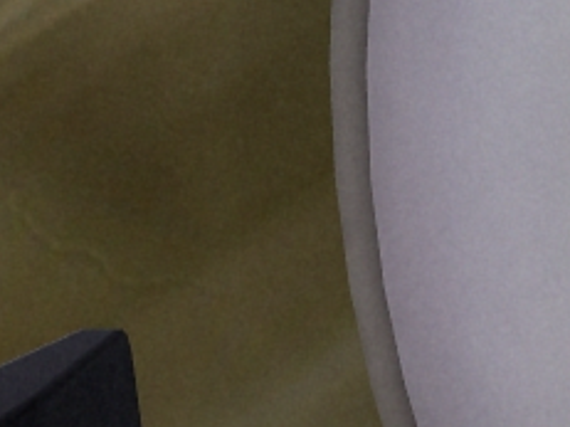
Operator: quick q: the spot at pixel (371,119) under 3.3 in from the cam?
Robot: No.
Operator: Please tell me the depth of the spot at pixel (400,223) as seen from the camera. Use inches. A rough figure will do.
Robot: 4 in.
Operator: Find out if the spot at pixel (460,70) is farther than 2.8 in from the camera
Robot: Yes.
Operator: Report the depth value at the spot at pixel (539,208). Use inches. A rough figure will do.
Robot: 4 in.
